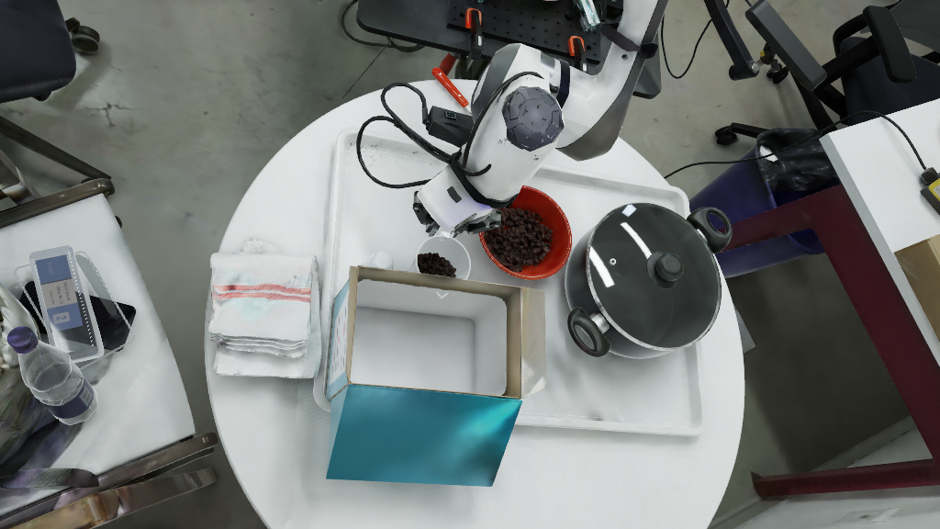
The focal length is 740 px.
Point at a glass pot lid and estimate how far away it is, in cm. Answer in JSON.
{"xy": [665, 280], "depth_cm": 114.0}
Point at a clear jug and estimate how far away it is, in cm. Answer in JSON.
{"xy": [451, 248], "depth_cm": 109.4}
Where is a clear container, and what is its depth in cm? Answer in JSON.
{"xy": [75, 316], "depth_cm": 107.4}
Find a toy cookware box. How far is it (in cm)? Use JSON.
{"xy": [452, 354], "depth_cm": 112.3}
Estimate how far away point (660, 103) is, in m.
2.468
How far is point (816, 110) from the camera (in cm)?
250.5
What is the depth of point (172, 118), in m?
1.892
